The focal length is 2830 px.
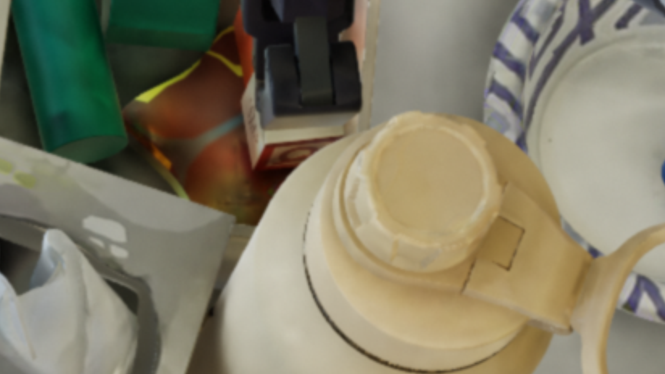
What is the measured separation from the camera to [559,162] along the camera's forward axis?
103.9 cm

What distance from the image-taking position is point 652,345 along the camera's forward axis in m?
1.024

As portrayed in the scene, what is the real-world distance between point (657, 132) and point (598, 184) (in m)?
0.032

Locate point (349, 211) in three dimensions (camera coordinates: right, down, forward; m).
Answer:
(0.005, 0.007, 0.755)

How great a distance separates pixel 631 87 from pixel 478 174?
313mm

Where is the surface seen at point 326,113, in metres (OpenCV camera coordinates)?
(-0.002, -0.022, 0.849)

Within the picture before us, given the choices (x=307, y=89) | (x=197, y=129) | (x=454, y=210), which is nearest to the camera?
(x=454, y=210)

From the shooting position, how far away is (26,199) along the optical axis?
86.0 cm

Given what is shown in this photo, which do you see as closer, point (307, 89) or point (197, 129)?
point (307, 89)

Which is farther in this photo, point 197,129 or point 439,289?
point 197,129

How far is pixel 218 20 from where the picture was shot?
3.374 ft

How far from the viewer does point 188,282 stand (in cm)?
86.1

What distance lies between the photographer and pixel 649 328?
102.6 cm

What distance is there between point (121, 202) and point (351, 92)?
79 millimetres

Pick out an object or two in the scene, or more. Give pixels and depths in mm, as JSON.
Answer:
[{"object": "green cylinder", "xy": [94, 134], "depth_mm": 974}]

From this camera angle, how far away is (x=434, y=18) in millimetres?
1050

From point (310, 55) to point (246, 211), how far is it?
0.515 feet

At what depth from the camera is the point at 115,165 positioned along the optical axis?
1.003 meters
